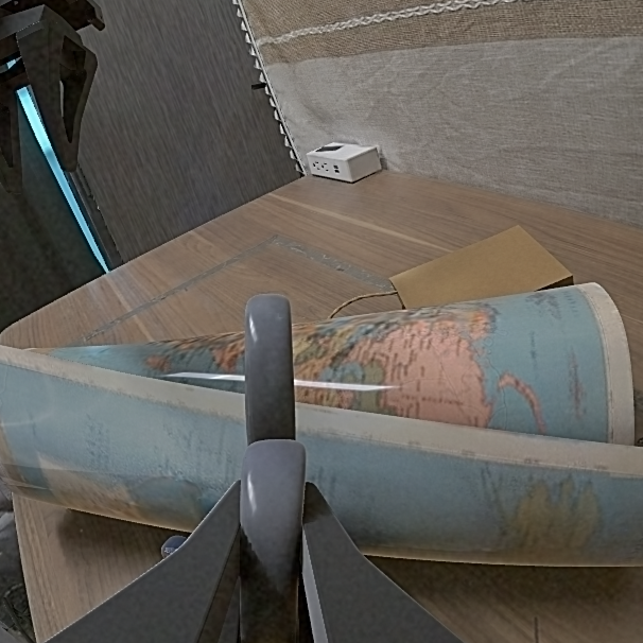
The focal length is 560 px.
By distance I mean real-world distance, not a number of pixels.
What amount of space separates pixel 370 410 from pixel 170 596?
0.236 meters

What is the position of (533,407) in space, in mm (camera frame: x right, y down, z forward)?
(108, 44, 268)

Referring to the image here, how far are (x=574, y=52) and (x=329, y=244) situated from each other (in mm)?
414

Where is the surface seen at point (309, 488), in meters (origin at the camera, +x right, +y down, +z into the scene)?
(-0.002, 0.032, 0.103)

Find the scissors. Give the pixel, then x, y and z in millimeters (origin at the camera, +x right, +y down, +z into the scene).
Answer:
(270,611), at (-8, 48, 83)

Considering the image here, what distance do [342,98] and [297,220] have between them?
0.841 feet

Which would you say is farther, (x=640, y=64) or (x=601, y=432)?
(x=640, y=64)

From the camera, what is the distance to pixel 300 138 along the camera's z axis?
1117 mm

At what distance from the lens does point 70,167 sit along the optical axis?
266mm

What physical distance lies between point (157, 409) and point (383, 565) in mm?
178

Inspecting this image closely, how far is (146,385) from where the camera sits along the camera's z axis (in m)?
0.282

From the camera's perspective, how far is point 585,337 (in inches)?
10.84

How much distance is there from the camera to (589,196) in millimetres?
637

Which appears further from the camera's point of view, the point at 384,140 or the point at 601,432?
the point at 384,140

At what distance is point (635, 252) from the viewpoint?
551 millimetres

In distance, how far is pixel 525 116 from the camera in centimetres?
65.2

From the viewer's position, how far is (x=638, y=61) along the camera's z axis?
471mm

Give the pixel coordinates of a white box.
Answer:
[344, 163]

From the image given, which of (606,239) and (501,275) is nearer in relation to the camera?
(501,275)
